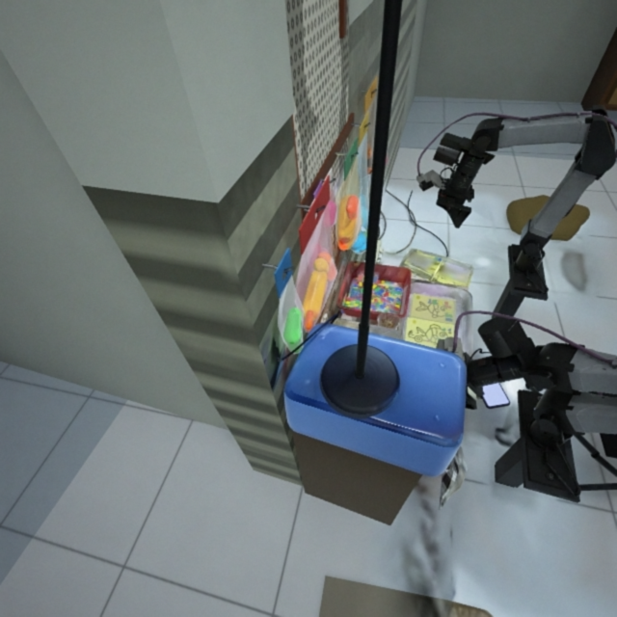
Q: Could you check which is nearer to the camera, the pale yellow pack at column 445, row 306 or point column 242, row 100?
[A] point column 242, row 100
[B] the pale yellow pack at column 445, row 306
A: A
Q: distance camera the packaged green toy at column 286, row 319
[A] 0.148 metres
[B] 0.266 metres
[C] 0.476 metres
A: C
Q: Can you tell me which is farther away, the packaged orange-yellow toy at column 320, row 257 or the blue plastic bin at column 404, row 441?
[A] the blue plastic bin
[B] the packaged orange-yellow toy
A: B
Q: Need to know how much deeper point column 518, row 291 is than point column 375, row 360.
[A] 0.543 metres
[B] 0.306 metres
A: A
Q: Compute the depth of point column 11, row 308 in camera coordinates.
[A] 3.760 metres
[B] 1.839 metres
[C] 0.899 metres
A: C
